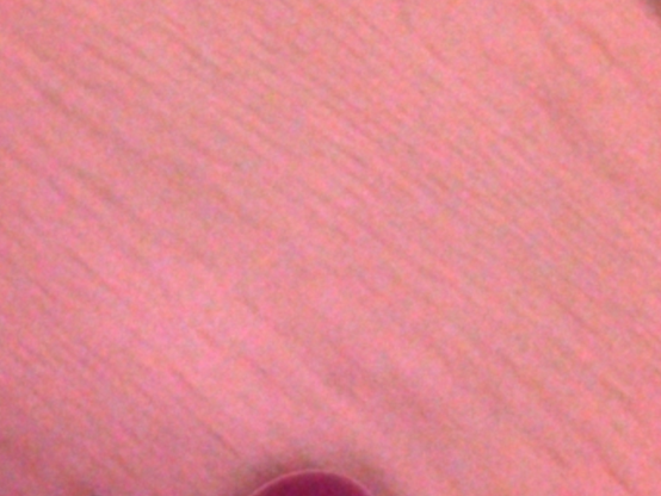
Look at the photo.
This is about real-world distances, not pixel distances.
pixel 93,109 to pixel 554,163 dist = 13.8 cm
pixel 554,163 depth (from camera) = 19.0 cm
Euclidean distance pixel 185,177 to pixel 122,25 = 5.1 cm
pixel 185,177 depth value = 18.9 cm
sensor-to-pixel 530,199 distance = 19.0 cm
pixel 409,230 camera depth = 18.9 cm
